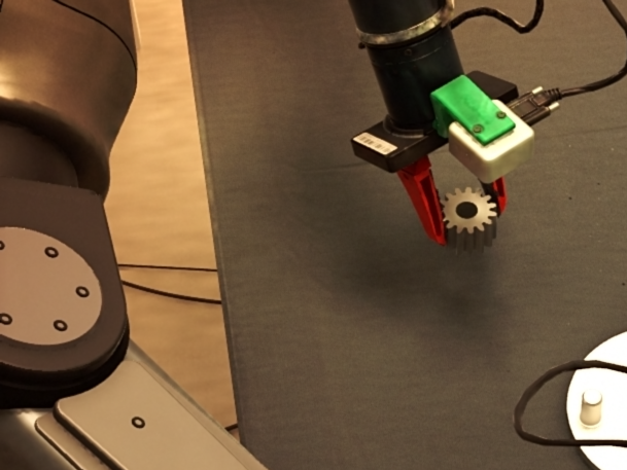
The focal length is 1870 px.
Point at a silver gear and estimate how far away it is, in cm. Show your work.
Pixel: (461, 214)
Endpoints: (466, 189), (473, 249)
Size in the image = √((473 - 466)² + (249 - 189)²) = 60 px
Real size ≈ 4.3 cm
Distance from the camera = focal length × real size / size in the image = 1870 × 4.3 / 60 = 134.0 cm
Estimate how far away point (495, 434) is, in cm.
126.8
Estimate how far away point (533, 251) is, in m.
1.364
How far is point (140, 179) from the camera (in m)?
2.572
